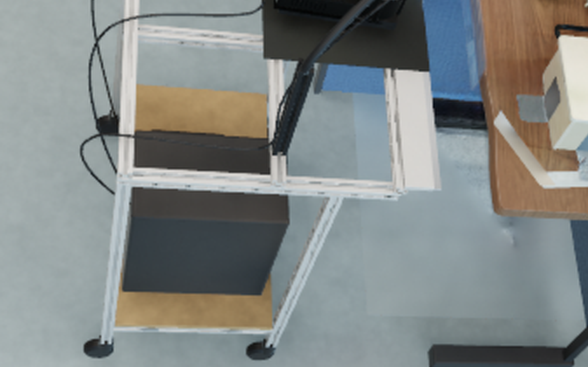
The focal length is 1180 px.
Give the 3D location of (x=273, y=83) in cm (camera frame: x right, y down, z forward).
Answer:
(-3.0, -14.6, 173.5)

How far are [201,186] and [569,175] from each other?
0.55 meters

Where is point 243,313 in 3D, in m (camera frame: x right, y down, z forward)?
(-0.091, 0.235, 2.156)

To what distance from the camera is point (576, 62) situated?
1732 mm

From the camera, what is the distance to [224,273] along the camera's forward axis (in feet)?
6.82

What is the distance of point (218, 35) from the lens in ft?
5.87

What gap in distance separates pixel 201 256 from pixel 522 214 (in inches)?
22.58

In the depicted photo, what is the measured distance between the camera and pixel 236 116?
2351mm

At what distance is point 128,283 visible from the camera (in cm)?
210.2

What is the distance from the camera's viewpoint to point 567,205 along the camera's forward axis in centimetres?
173.2

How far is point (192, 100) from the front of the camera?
2.35 meters

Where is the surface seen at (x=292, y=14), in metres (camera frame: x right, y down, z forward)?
(-0.002, -0.251, 1.775)

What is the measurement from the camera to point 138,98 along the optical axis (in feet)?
7.65

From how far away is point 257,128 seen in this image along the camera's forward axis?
7.696ft
